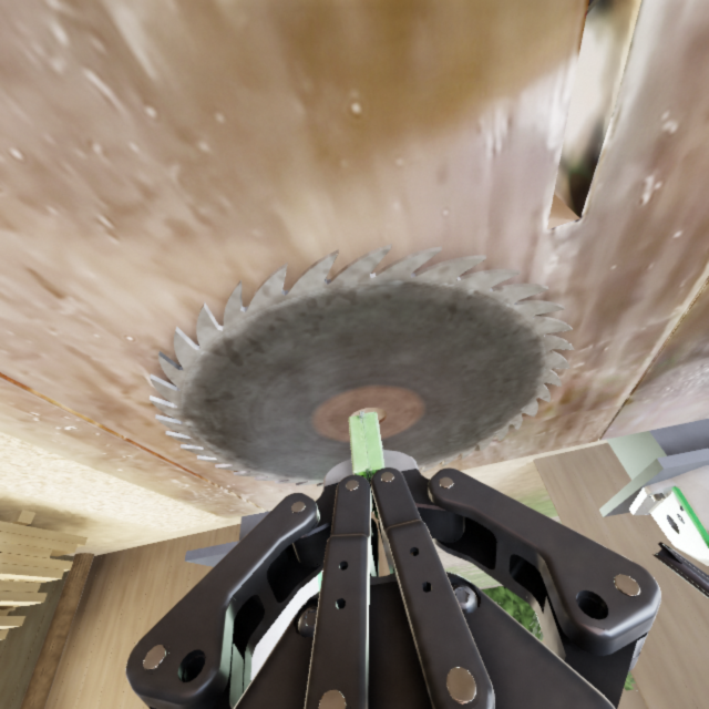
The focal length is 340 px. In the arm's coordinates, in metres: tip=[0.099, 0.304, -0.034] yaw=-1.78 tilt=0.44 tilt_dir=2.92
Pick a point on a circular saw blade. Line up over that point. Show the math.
Circular saw blade: at (294, 400)
Spot straight below the gripper: (353, 357)
Error right in the image ≈ -0.043 m
Error up in the image ≈ -0.034 m
Image right, in the arm's axes = (cos(yaw), sin(yaw)) = (cos(-1.78), sin(-1.78)) = (-0.208, -0.978)
Image up, in the arm's axes = (-sin(yaw), cos(yaw)) = (0.978, -0.208)
Move = error right * image right + error up * image up = -0.043 * (-0.208, -0.978) + (-0.034) * (0.978, -0.208) = (-0.024, 0.049) m
Goal = tip + move = (0.099, 0.304) + (-0.024, 0.049) = (0.075, 0.353) m
Distance to move = sqrt((-0.024)^2 + 0.049^2) = 0.055 m
Lined up before moving (within 0.02 m)? 0.055 >= 0.02, so no
